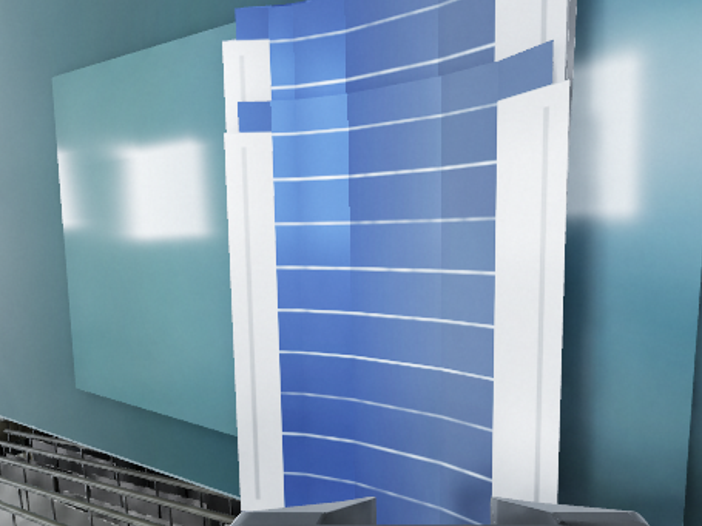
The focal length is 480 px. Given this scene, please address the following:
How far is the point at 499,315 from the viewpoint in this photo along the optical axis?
174 mm

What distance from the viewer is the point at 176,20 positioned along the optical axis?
12.30 inches

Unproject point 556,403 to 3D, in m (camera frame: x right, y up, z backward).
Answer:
(0.070, -0.047, -0.152)

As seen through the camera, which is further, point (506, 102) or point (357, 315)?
point (357, 315)

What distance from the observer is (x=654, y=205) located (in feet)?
0.50

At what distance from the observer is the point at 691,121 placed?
14.6cm

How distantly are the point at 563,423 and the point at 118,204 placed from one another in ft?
1.02

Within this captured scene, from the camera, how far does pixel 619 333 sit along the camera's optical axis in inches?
6.34

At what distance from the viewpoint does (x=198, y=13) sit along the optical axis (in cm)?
30.0

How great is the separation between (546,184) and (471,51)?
0.207 ft

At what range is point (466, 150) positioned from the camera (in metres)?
0.18

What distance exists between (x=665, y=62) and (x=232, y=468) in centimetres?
30.1

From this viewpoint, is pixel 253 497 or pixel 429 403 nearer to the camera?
pixel 429 403

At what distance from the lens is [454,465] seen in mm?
192

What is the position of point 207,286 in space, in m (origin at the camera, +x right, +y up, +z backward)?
(-0.081, -0.015, -0.302)

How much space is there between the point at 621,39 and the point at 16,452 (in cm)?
79.9

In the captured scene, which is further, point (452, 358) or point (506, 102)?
point (452, 358)
